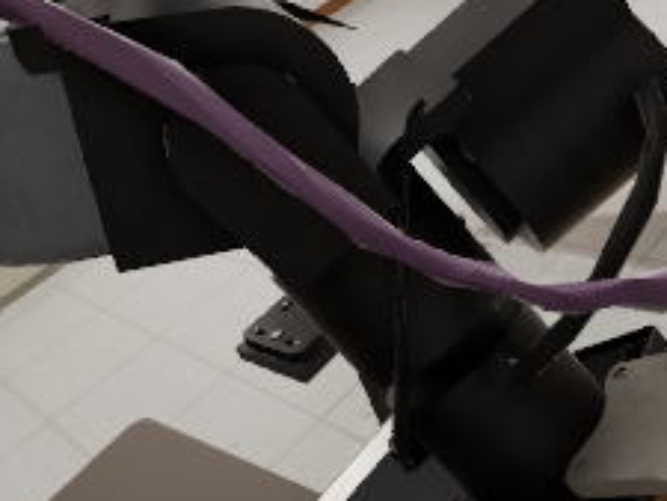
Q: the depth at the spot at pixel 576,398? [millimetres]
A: 223mm.
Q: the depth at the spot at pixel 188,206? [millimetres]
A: 179mm.
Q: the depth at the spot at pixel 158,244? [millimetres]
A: 181mm.
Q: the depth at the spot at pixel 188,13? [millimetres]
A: 161mm.
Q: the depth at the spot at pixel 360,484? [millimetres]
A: 433mm.
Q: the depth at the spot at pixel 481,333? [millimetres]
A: 225mm.
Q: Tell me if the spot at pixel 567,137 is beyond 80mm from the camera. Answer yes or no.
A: Yes.
